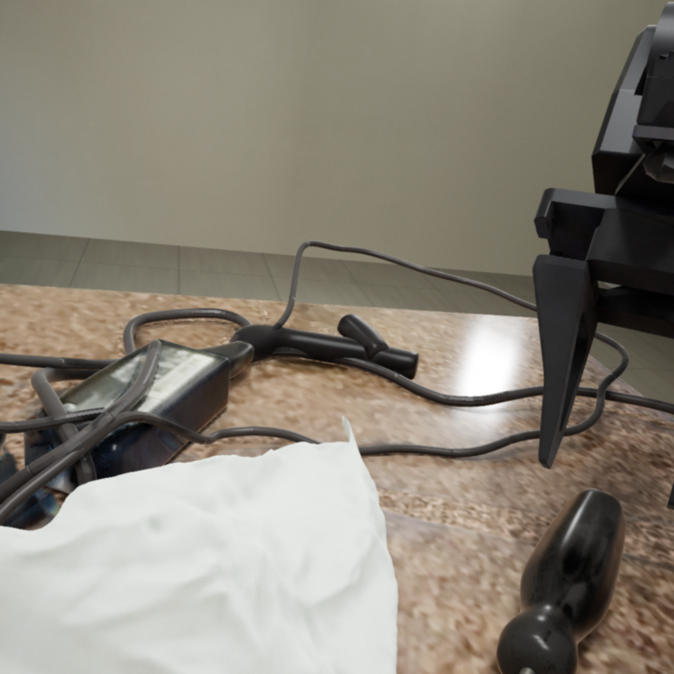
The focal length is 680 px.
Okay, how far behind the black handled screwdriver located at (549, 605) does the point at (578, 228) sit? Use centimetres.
5
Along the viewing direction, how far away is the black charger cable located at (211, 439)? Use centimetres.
32
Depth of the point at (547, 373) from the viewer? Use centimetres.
26
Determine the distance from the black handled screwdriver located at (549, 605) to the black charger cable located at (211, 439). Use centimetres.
16
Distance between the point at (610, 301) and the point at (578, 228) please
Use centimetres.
4
